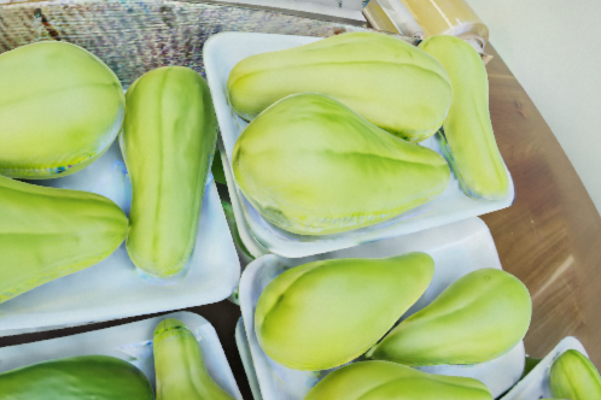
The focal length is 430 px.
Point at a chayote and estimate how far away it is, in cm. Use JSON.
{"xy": [162, 172], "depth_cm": 20.8}
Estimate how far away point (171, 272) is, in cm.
19.6
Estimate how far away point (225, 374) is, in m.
0.232
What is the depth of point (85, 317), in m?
0.165
